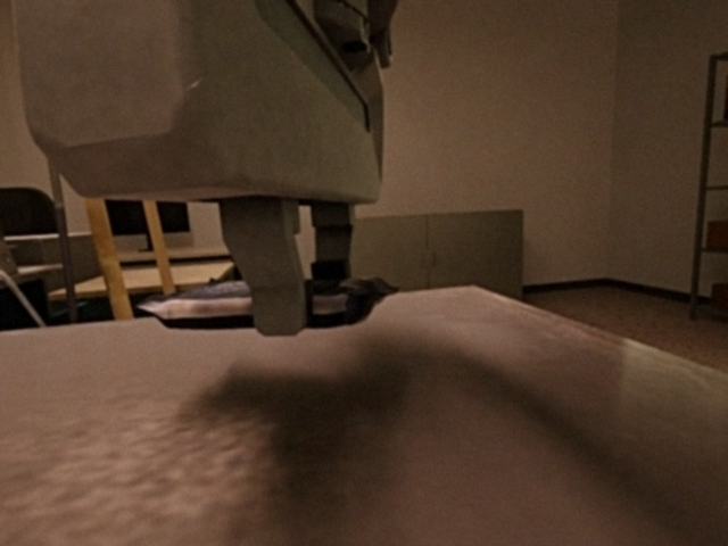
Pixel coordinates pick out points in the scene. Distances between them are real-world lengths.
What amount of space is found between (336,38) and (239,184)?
0.094 m

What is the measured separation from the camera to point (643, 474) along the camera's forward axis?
11.4 centimetres

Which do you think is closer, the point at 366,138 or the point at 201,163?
the point at 201,163

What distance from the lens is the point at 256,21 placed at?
8.6cm

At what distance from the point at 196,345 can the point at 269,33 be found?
0.213 m

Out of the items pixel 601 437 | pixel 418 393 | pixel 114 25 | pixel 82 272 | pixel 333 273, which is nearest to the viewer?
pixel 114 25

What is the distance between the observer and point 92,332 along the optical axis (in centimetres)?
29.8

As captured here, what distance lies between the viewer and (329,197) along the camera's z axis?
0.476 ft

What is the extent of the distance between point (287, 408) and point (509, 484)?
91 mm

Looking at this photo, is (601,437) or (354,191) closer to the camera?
(601,437)

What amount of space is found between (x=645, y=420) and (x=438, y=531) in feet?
0.316

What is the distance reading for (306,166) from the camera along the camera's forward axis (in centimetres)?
11.3

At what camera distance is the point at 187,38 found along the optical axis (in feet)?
0.207

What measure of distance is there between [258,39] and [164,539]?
0.125 metres

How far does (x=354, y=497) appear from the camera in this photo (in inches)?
4.36

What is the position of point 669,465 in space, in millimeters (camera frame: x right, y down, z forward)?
(93, 59, 117)

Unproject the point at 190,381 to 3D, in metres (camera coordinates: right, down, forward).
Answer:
(-0.088, 0.055, 0.197)

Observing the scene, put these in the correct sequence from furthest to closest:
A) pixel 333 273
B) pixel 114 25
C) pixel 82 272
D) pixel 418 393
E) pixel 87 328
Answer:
pixel 82 272 → pixel 87 328 → pixel 333 273 → pixel 418 393 → pixel 114 25

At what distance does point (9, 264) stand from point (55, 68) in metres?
0.891

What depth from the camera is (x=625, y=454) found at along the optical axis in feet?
0.406

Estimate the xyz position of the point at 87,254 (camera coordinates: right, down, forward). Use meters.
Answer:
(-0.906, -0.061, 1.265)

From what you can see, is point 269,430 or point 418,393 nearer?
point 269,430

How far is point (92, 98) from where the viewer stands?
65 millimetres
